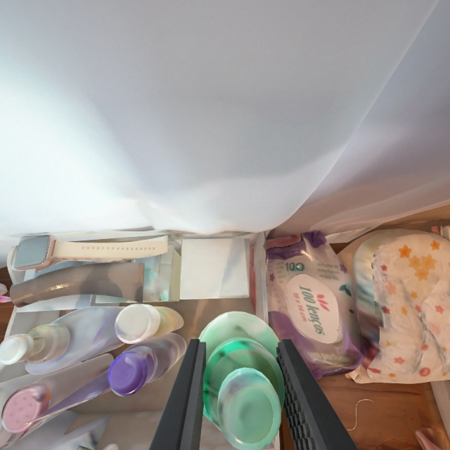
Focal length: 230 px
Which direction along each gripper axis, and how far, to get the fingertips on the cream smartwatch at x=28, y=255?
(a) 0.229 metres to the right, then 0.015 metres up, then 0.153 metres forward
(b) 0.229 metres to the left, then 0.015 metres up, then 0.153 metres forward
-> (b)
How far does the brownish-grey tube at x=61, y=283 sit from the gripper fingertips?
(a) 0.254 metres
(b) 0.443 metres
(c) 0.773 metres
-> (a)
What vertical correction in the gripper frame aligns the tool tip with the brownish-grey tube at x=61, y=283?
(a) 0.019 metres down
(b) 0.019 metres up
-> (a)
